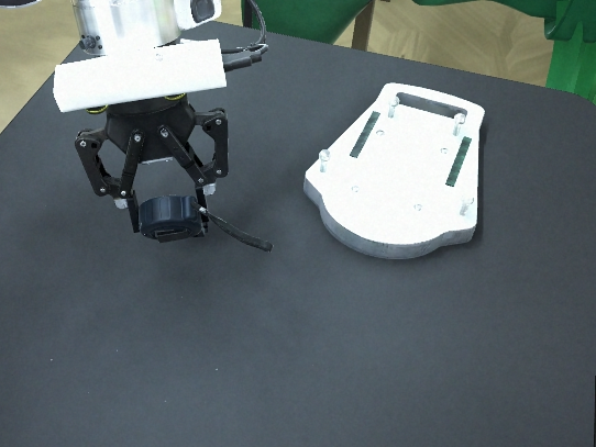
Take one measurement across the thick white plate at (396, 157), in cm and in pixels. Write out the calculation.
Physical size ≈ 18.3 cm
Opposite edges: (312, 165), (478, 177)
Apparent size = √((478 - 312)² + (177 - 165)²) = 166 px
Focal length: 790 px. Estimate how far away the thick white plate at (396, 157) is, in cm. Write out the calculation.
Distance from the camera = focal length × physical size / apparent size = 790 × 18.3 / 166 = 87.1 cm
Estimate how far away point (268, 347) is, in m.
0.733
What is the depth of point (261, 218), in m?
0.848
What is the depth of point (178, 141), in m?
0.717
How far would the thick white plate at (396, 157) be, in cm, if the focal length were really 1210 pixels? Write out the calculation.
Distance from the camera = focal length × physical size / apparent size = 1210 × 18.3 / 166 = 133.4 cm
